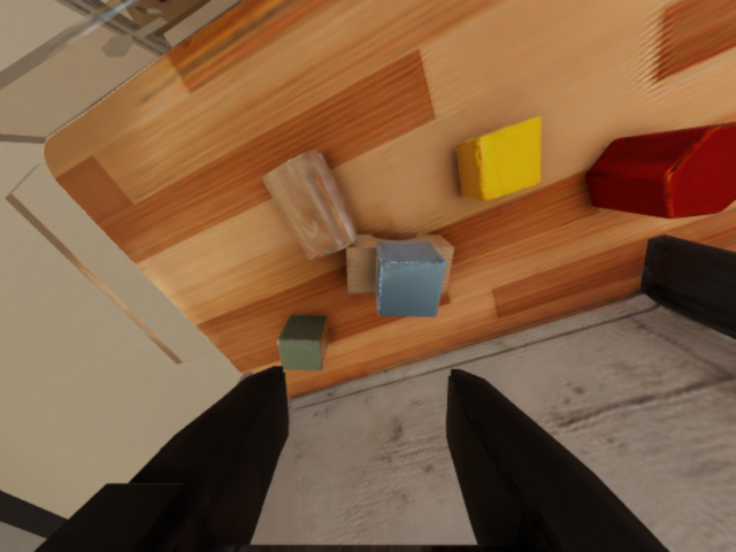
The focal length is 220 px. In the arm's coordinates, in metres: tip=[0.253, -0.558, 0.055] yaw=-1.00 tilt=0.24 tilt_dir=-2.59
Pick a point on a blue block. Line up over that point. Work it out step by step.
Blue block: pixel (409, 281)
Where the gripper would land: (368, 275)
Gap right in the image ≈ 0.018 m
Gap up in the image ≈ 0.025 m, ignoring height (the point only appears below the landing spot because of the viewpoint)
Image right, in the arm's axes = (cos(yaw), sin(yaw)) = (cos(-1.00), sin(-1.00)) = (0.540, -0.841)
Image up, in the arm's axes = (-sin(yaw), cos(yaw)) = (0.841, 0.540)
Move = gap right × image right + gap up × image up = 0.018 × (0.540, -0.841) + 0.025 × (0.841, 0.540) = (0.031, -0.002) m
Goal = tip + move = (0.253, -0.558) + (0.031, -0.002) = (0.284, -0.560) m
Length of the move = √(0.031² + (-0.002)²) = 0.031 m
Lined up to begin with (within 0.02 m)? 0.031 ≥ 0.02, so no
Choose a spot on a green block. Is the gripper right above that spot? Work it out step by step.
Green block: pixel (307, 349)
Where the gripper would land: (368, 275)
Gap right in the image ≈ -0.043 m
Gap up in the image ≈ -0.043 m
Image right, in the arm's axes = (cos(yaw), sin(yaw)) = (cos(-1.00), sin(-1.00)) = (0.540, -0.841)
Image up, in the arm's axes = (-sin(yaw), cos(yaw)) = (0.841, 0.540)
Move = gap right × image right + gap up × image up = -0.043 × (0.540, -0.841) + (-0.043) × (0.841, 0.540) = (-0.059, 0.013) m
Goal = tip + move = (0.253, -0.558) + (-0.059, 0.013) = (0.194, -0.545) m
Length of the move = √((-0.059)² + 0.013²) = 0.060 m
Lined up (within 0.02 m)? 0.060 ≥ 0.02, so no
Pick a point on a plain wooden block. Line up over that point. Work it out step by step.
Plain wooden block: pixel (316, 230)
Where the gripper would land: (368, 275)
Gap right in the image ≈ -0.027 m
Gap up in the image ≈ 0.041 m
Image right, in the arm's axes = (cos(yaw), sin(yaw)) = (cos(-1.00), sin(-1.00)) = (0.540, -0.841)
Image up, in the arm's axes = (-sin(yaw), cos(yaw)) = (0.841, 0.540)
Move = gap right × image right + gap up × image up = -0.027 × (0.540, -0.841) + 0.041 × (0.841, 0.540) = (0.020, 0.045) m
Goal = tip + move = (0.253, -0.558) + (0.020, 0.045) = (0.273, -0.513) m
Length of the move = √(0.020² + 0.045²) = 0.049 m
Lined up to begin with (within 0.02 m)? 0.049 ≥ 0.02, so no
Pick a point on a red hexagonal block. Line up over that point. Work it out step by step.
Red hexagonal block: pixel (677, 168)
Where the gripper would land: (368, 275)
Gap right in the image ≈ 0.132 m
Gap up in the image ≈ 0.071 m
Image right, in the arm's axes = (cos(yaw), sin(yaw)) = (cos(-1.00), sin(-1.00)) = (0.540, -0.841)
Image up, in the arm's axes = (-sin(yaw), cos(yaw)) = (0.841, 0.540)
Move = gap right × image right + gap up × image up = 0.132 × (0.540, -0.841) + 0.071 × (0.841, 0.540) = (0.131, -0.073) m
Goal = tip + move = (0.253, -0.558) + (0.131, -0.073) = (0.384, -0.631) m
Length of the move = √(0.131² + (-0.073)²) = 0.150 m
Lined up to begin with (within 0.02 m)? 0.150 ≥ 0.02, so no
